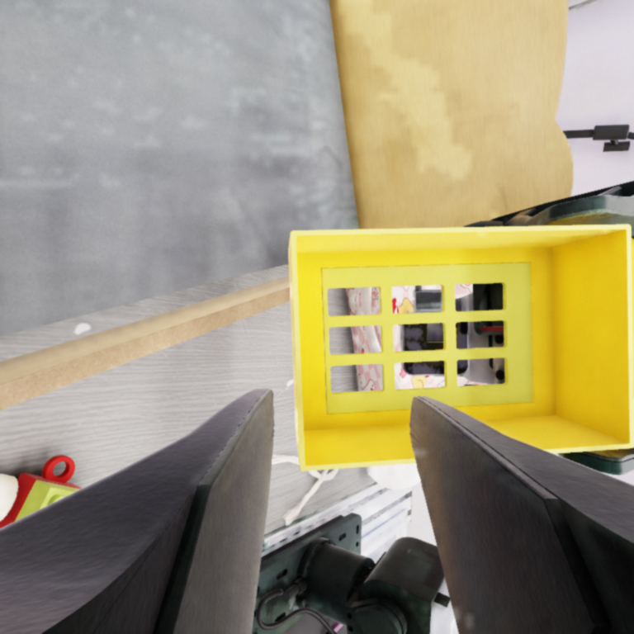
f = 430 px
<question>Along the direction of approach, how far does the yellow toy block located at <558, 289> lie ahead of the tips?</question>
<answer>55 mm.</answer>
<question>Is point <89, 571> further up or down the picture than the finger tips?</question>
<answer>Down.</answer>
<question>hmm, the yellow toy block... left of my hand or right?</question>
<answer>Right.</answer>
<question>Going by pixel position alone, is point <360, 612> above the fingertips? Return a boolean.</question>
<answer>False.</answer>
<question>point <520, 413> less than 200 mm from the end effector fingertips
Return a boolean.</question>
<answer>True</answer>
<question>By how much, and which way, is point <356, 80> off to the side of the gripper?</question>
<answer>Right by 31 mm.</answer>
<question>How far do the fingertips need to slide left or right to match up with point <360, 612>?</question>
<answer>Right by 32 mm.</answer>
